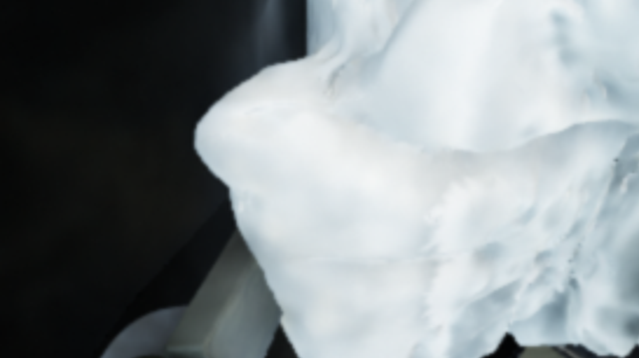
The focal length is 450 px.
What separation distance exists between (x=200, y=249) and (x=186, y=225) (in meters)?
0.012

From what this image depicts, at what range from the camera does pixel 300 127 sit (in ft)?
0.257

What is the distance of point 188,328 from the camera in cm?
9.2

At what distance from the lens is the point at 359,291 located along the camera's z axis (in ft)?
0.322

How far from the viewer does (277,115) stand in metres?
0.080

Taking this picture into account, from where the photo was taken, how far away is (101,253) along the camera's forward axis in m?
0.105

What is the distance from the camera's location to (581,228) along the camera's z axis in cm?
9.2

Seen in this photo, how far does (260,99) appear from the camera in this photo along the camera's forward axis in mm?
81

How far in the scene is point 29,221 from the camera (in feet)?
0.291

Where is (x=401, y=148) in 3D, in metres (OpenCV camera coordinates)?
(0.017, -0.006, 0.085)

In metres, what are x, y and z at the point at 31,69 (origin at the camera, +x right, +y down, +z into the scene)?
(-0.035, -0.016, 0.076)

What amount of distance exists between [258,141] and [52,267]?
0.042 metres

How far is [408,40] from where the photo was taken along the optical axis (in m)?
0.072

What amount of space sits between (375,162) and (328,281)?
0.029 metres

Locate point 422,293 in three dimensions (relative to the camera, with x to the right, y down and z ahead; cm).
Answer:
(2.4, 2.5, 9.9)

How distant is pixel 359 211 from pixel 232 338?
1.29 inches
